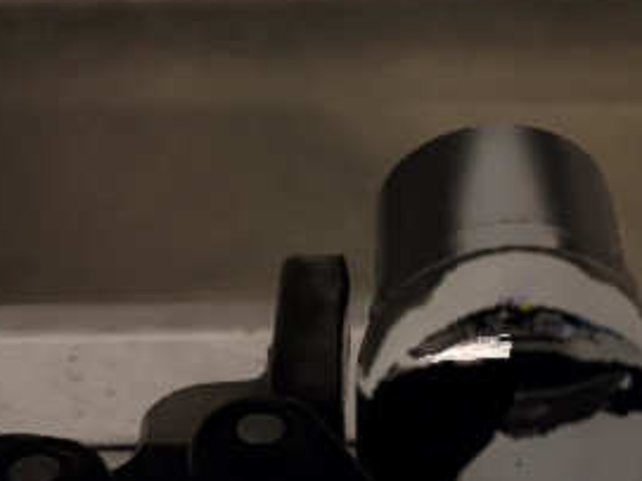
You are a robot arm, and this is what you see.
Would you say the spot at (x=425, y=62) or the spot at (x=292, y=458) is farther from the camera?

The spot at (x=425, y=62)

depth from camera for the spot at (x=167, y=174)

About 36.7 cm

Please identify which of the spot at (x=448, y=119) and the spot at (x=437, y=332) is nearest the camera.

The spot at (x=437, y=332)

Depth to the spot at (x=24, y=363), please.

About 31.4 cm

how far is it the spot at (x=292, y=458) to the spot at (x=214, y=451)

About 0.7 cm

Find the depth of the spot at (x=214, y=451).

About 11.9 cm

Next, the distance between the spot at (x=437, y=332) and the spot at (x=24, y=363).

About 22.1 cm

